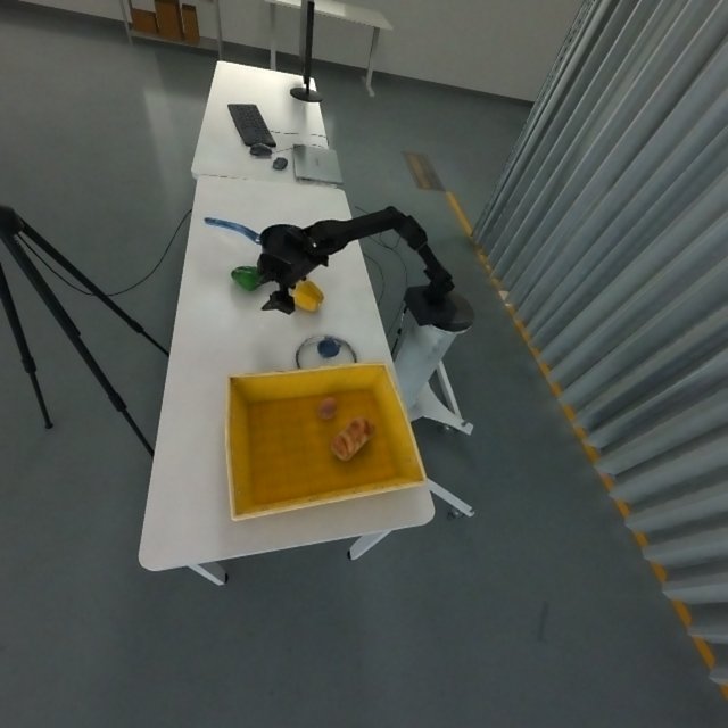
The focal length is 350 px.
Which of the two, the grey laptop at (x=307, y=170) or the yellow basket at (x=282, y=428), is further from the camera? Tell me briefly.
The grey laptop sits farther back.
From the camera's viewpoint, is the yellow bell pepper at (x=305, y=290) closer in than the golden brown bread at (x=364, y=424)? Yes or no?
No
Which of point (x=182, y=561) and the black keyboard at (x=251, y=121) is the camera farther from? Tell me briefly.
The black keyboard at (x=251, y=121) sits farther back.
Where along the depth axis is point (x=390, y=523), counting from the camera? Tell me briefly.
Somewhere near 30.0 inches.
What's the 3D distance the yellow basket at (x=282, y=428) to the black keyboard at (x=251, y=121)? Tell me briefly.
66.1 inches or so.
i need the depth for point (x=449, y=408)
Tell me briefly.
Maybe 75.7 inches.
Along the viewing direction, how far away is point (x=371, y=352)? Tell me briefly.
The camera is 40.9 inches from point (x=371, y=352).
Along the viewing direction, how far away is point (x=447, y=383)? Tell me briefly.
77.6 inches.
